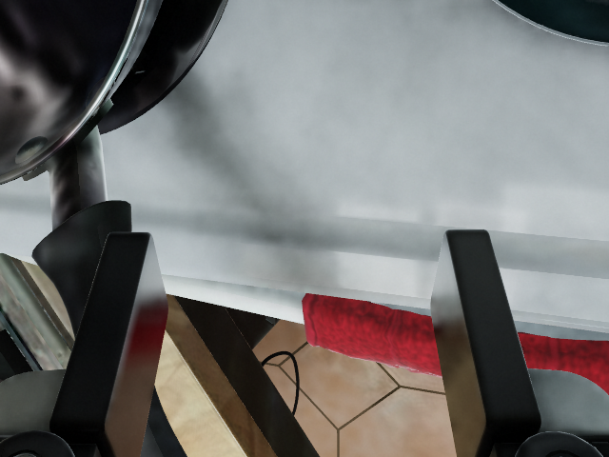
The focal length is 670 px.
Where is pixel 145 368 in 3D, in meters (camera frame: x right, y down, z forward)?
(-0.026, 0.023, 0.108)

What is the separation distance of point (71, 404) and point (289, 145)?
0.152m

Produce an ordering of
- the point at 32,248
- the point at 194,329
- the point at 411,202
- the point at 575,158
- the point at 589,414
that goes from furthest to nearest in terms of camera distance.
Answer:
the point at 194,329, the point at 32,248, the point at 411,202, the point at 575,158, the point at 589,414

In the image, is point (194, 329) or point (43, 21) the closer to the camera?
point (43, 21)

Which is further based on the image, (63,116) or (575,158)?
(63,116)

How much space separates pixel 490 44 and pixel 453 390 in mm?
124

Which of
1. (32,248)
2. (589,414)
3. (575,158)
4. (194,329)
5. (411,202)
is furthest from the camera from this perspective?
(194,329)

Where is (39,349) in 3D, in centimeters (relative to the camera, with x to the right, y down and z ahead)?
(-19.4, 8.9, 49.5)

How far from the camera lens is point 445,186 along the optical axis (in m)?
0.215

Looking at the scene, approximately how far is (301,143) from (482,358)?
14.4 cm

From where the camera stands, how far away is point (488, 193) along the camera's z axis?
0.691ft

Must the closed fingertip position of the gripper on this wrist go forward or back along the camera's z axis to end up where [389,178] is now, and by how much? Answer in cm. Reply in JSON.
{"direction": "forward", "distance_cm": 9.8}

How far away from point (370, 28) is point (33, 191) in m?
0.155

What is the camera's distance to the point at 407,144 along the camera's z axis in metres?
0.215

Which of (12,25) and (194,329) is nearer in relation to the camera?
(12,25)

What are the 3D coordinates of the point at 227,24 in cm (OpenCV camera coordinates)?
(-2.5, -6.8, 22.4)

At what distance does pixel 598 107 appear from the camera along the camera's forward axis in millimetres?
192

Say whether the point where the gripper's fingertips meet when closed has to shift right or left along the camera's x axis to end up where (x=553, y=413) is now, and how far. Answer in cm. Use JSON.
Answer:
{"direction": "right", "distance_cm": 3.4}

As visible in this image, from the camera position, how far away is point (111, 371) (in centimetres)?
9.2

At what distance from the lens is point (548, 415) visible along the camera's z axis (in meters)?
0.090

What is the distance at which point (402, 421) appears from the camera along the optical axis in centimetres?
132.4

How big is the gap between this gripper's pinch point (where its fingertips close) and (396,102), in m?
0.104

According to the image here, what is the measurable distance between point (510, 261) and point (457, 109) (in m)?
0.050

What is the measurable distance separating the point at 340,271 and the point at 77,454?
0.499 feet

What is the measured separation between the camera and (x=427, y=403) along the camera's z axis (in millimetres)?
1291

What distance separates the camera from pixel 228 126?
23.5 cm

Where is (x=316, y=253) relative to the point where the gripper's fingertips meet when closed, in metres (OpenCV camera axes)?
(0.005, 0.003, 0.110)
